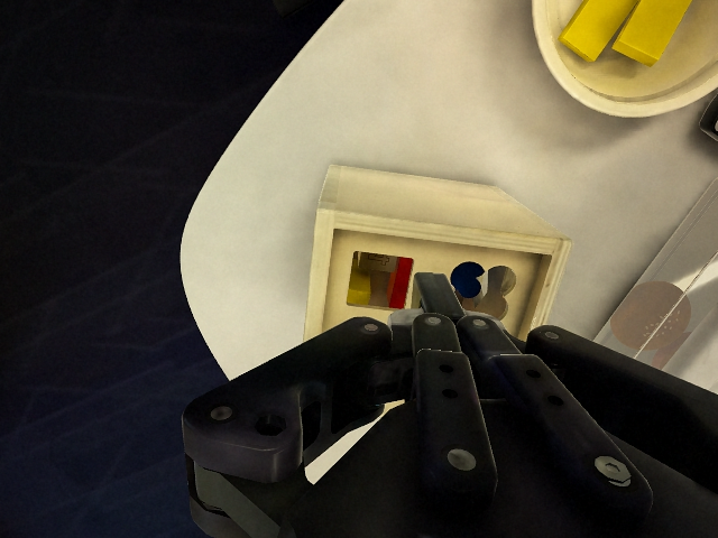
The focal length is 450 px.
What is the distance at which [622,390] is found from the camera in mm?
109

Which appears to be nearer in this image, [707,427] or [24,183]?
[707,427]

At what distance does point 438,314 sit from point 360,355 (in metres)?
0.03

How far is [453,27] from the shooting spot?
33.2 cm

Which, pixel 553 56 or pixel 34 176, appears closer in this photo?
pixel 553 56

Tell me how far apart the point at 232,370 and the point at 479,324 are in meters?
0.36

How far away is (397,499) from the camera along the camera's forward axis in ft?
0.24

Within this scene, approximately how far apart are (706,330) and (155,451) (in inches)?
60.18

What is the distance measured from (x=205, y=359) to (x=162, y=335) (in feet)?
0.45

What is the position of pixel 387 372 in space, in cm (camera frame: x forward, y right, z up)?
(12.1, 0.8, -2.8)

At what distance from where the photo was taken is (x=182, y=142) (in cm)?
108.4

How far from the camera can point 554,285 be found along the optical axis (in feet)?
0.83

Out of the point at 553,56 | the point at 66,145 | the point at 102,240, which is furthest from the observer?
the point at 102,240

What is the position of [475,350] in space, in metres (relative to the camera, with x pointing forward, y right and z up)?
(0.116, 0.030, -0.021)

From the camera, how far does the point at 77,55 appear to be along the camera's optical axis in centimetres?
101.1

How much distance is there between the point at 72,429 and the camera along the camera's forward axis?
55.05 inches

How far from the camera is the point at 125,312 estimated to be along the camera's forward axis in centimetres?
125.0
